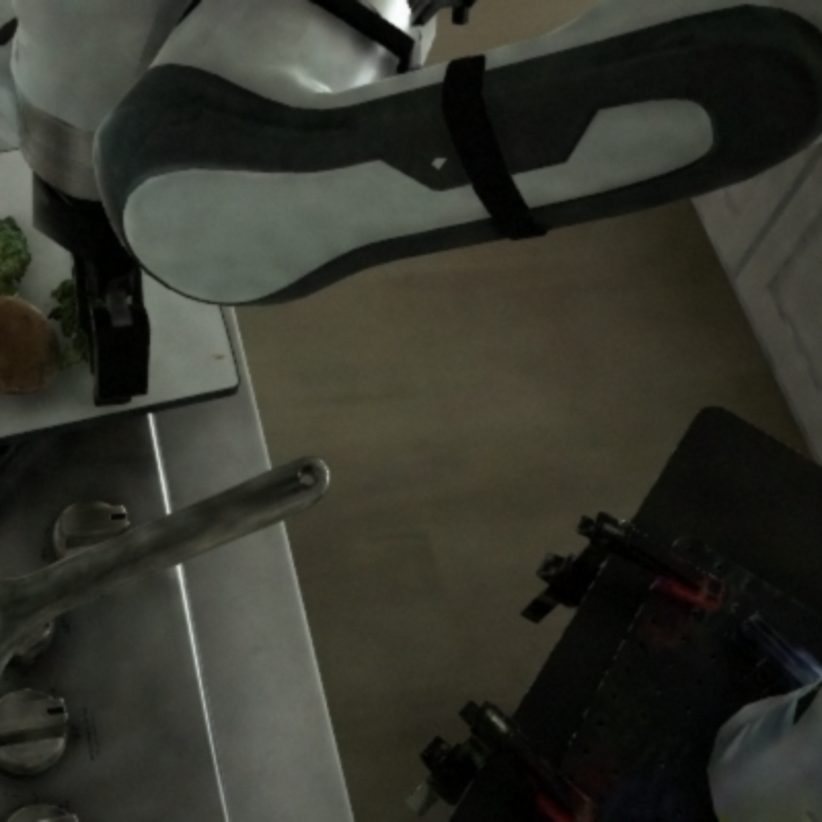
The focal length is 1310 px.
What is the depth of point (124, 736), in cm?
71.9
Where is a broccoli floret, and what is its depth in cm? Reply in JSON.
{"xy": [5, 247], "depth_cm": 79.3}
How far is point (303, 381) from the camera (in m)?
2.002
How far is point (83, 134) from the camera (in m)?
0.576
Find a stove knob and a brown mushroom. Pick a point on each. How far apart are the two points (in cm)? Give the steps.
Stove knob: at (31, 746), depth ≈ 68.1 cm
Brown mushroom: at (11, 354), depth ≈ 73.6 cm
Gap in the image plane ≈ 20.7 cm
Depth gap = 73.6 - 68.1 = 5.5 cm
Distance = √(gap in the image plane² + depth gap²) = √(20.7² + 5.5²) = 21.4 cm
